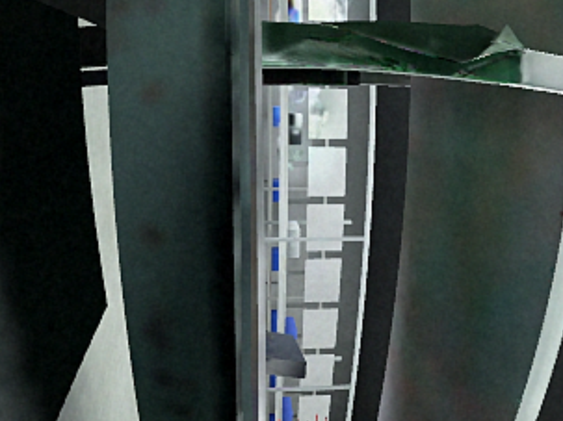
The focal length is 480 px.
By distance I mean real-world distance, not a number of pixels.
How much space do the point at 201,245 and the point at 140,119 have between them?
37 mm

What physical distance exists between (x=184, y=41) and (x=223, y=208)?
0.146 ft

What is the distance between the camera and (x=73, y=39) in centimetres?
32.7

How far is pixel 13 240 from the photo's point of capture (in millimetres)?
238

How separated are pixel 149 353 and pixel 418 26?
16.73 inches

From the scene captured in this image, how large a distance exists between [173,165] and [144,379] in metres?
0.07

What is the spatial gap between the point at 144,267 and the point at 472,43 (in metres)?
0.44

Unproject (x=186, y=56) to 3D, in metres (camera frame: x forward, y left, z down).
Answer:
(0.115, 0.023, -0.039)

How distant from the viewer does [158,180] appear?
122 mm

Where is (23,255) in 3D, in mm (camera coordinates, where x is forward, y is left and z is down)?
(250, 150, 25)

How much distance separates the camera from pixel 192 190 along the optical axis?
123 millimetres

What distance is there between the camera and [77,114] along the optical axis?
34.5 cm

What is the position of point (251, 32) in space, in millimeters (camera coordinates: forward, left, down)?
(110, 7, -43)

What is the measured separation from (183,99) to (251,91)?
0.02m

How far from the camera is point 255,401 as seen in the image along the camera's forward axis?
0.10 metres

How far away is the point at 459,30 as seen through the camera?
1.481 ft

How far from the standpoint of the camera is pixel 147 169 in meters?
0.12

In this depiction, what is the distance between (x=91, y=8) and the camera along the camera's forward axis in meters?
0.18
